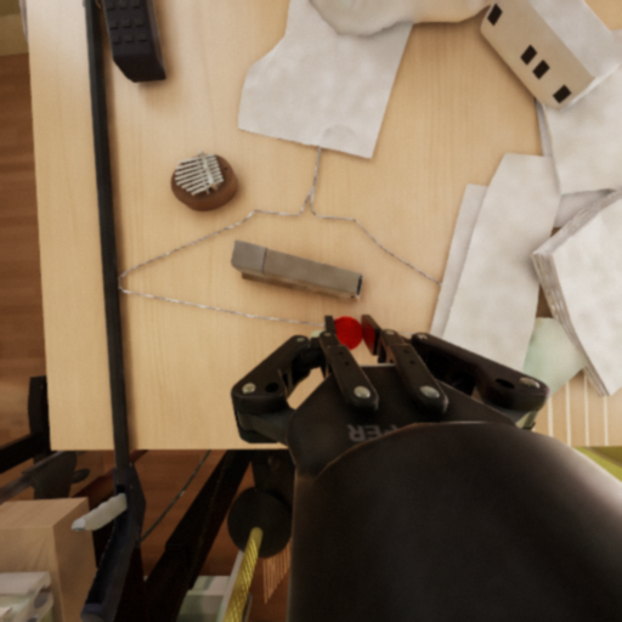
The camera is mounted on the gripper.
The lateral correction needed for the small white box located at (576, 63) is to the right.
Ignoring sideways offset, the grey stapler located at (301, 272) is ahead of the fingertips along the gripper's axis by 0.014 metres.
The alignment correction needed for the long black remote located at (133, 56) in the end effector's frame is 0.225 metres left and 0.261 metres up.
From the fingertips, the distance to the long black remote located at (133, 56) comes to 0.364 metres.
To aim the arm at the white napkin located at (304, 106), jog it 0.041 metres left and 0.220 metres up.
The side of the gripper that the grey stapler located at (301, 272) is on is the left.
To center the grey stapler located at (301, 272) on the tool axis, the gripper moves 0.041 metres left and 0.046 metres up.
